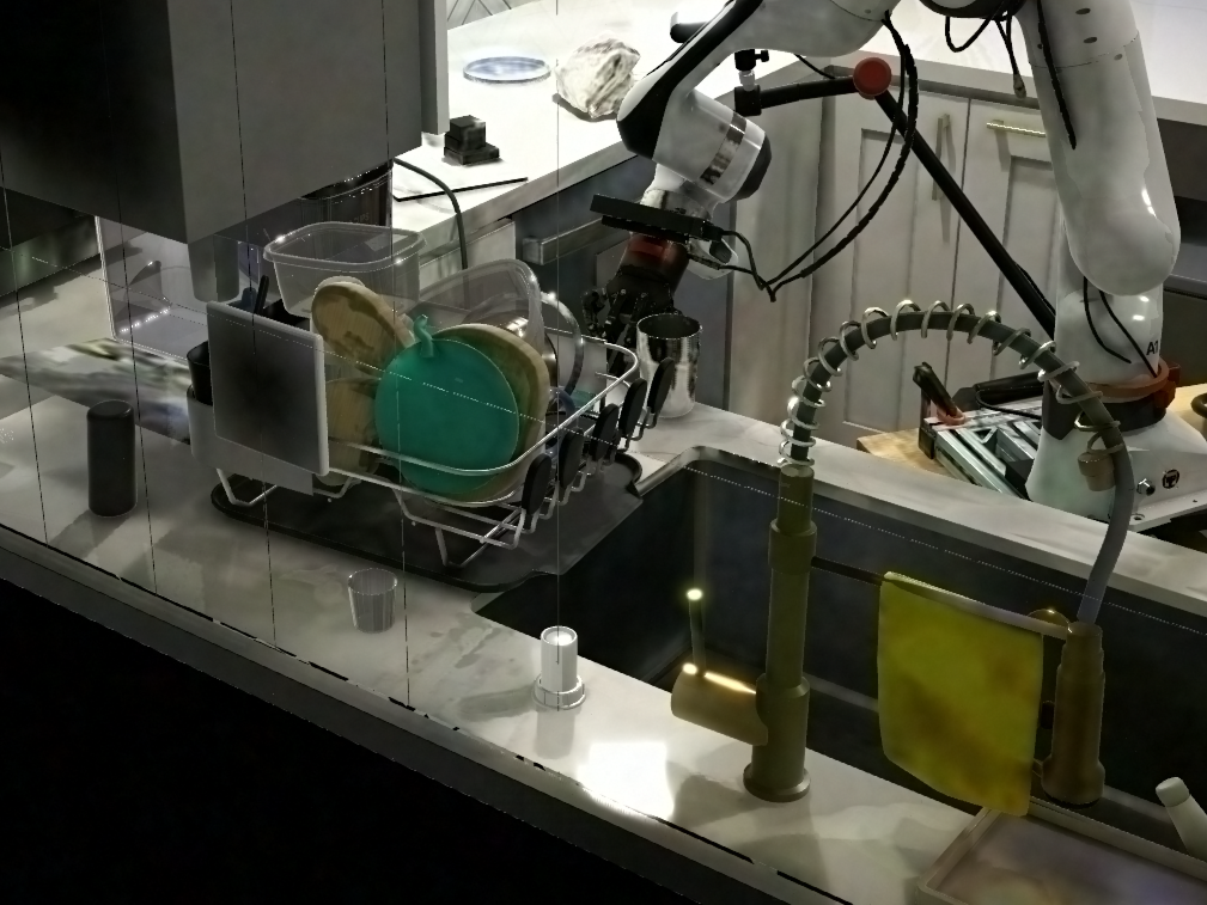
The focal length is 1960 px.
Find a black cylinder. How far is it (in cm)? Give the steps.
Location: (110, 485)
Endpoints: (110, 400), (112, 516)
Size in the image = sqrt((112 - 110)^2 + (516 - 400)^2) = 116 px
Real size: about 11.4 cm
Depth = focal length * real size / size in the image = 1960 * 11.4 / 116 = 192.6 cm
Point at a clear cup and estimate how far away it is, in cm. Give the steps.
Location: (381, 585)
Endpoints: (372, 569), (372, 633)
Size in the image = 633 - 569 = 64 px
Real size: about 5.7 cm
Depth = focal length * real size / size in the image = 1960 * 5.7 / 64 = 174.6 cm
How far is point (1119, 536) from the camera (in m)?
1.30
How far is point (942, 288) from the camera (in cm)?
350.4
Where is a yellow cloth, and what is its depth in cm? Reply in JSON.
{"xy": [955, 661], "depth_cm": 138.9}
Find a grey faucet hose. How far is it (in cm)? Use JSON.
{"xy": [1104, 564], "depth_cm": 130.7}
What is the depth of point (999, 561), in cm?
186.2
